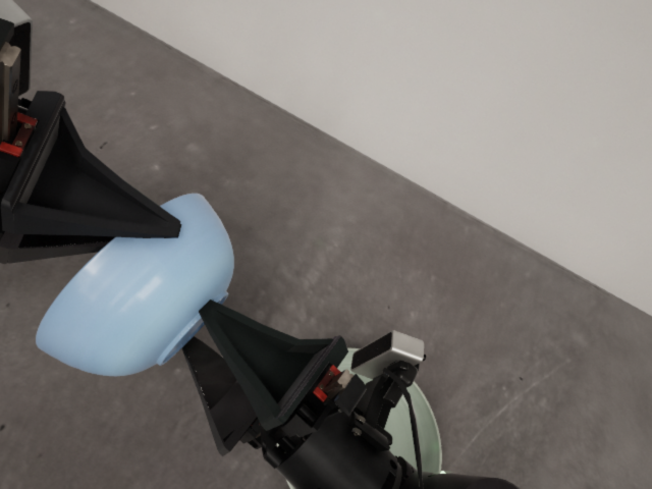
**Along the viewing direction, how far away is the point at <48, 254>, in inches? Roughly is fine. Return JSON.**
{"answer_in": 9}

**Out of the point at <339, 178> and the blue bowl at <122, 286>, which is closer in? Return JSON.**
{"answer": "blue bowl at <122, 286>"}

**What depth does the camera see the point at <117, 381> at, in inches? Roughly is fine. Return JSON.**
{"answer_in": 18}

